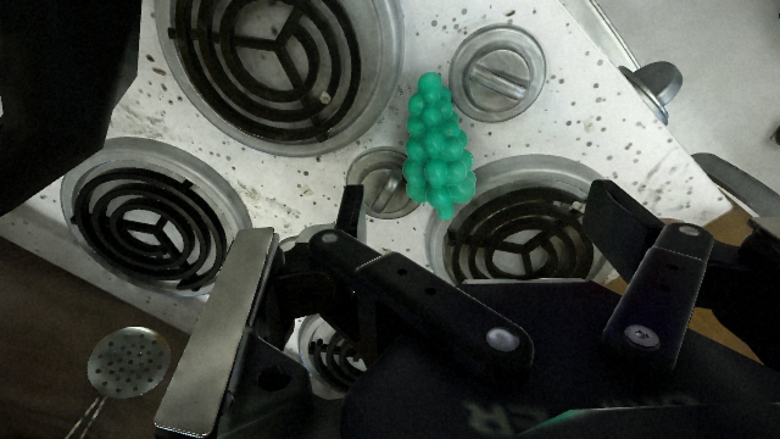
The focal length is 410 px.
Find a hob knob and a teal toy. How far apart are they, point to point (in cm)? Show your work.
Hob knob: at (505, 68), depth: about 22.0 cm
Teal toy: at (444, 151), depth: about 22.5 cm
Difference in the image plane: about 5.4 cm
Depth difference = 22.5 - 22.0 = 0.5 cm
Straight-line distance = sqrt(difference in the image plane^2 + depth difference^2) = sqrt(5.4^2 + 0.5^2) = 5.4 cm
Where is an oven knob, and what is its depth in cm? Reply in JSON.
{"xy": [657, 76], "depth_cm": 27.4}
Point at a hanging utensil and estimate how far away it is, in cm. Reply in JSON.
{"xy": [150, 337], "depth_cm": 28.7}
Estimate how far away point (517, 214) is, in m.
0.26
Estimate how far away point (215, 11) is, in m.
0.22
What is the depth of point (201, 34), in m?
0.21
